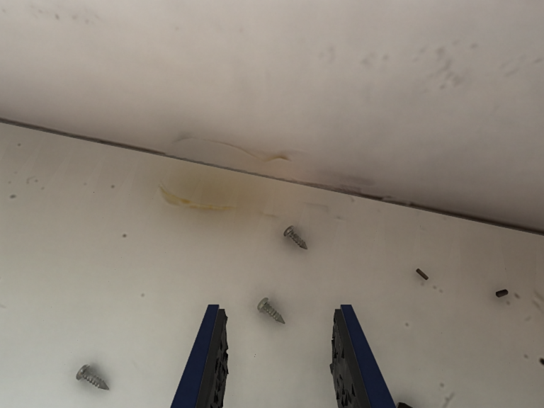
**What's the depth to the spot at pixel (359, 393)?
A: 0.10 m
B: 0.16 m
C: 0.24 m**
A

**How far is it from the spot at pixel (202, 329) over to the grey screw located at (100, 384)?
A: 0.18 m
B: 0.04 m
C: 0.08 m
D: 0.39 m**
C

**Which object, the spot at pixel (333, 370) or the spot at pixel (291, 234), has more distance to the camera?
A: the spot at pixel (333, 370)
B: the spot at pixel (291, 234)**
B

